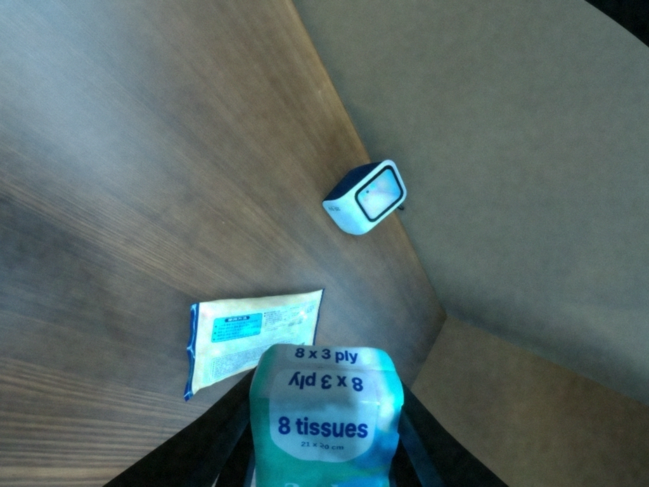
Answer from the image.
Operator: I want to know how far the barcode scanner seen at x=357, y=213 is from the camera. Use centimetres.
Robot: approximately 34.0cm
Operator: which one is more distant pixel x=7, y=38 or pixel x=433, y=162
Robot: pixel x=433, y=162
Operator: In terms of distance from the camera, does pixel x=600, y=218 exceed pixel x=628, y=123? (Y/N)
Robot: Y
